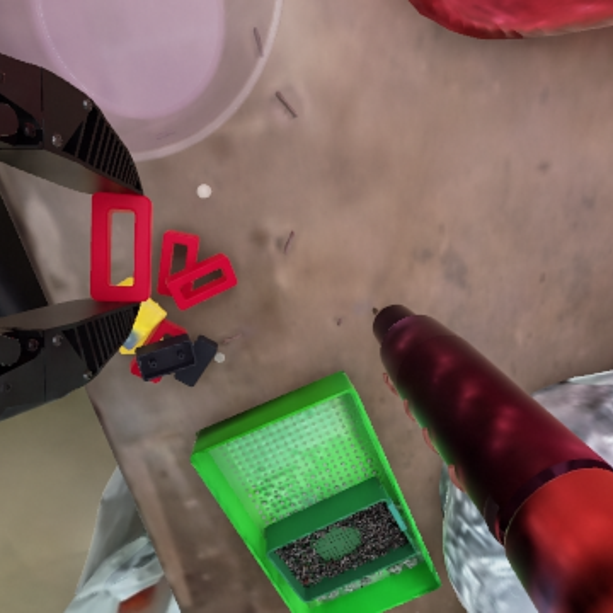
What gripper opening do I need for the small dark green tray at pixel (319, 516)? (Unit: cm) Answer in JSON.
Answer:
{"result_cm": 8.4}
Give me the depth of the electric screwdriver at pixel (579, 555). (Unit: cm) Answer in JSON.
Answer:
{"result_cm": 8.2}
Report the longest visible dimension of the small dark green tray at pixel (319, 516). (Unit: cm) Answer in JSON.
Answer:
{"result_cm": 12.1}
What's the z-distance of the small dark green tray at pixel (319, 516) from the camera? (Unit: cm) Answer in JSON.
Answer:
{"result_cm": 36.0}
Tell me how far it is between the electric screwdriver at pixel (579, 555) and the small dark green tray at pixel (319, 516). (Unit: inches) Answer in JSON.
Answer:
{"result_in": 12.2}
